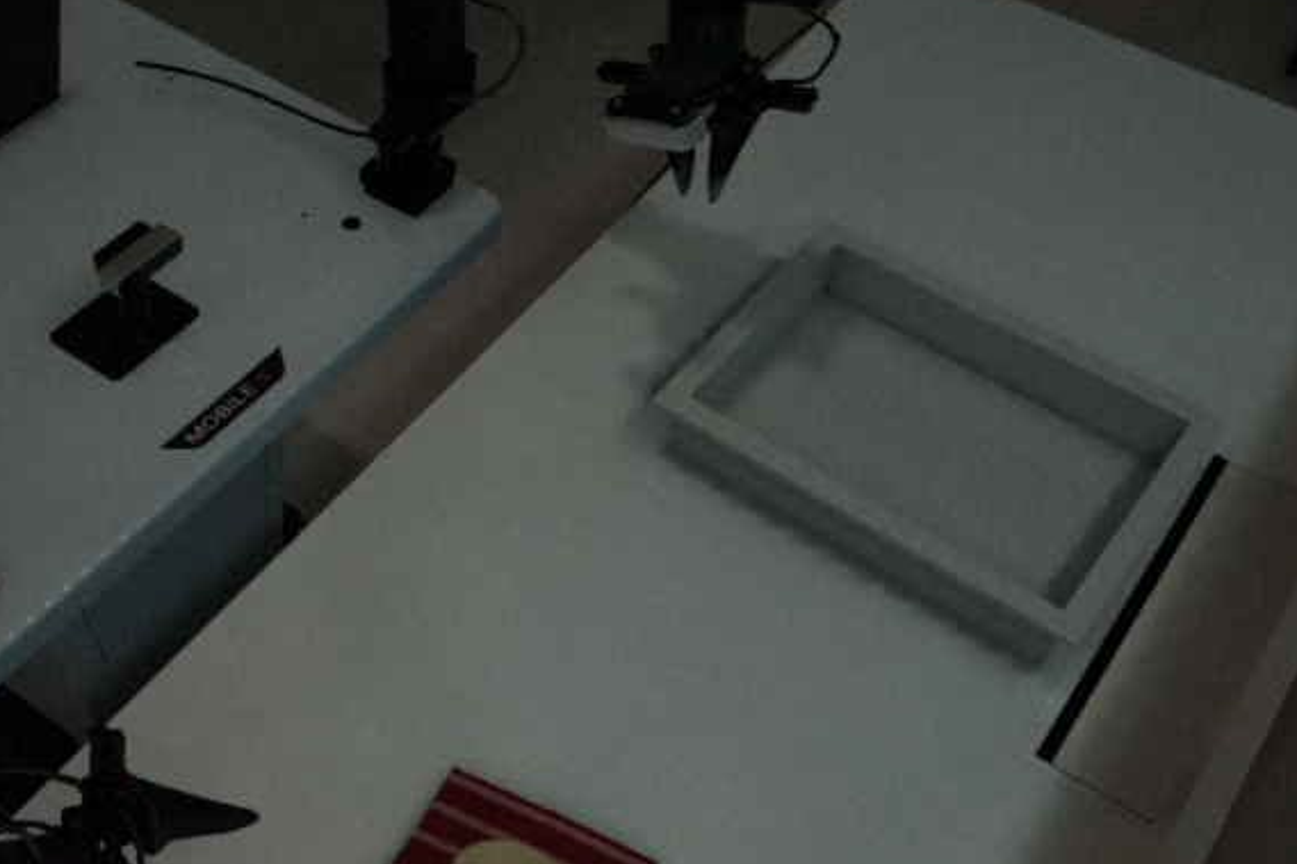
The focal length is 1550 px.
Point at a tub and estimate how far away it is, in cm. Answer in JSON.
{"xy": [881, 466], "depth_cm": 129.8}
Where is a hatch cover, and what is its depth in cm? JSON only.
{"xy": [1156, 742], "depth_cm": 115.1}
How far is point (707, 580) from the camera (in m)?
1.229
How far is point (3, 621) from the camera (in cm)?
118.7
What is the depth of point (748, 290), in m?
1.426
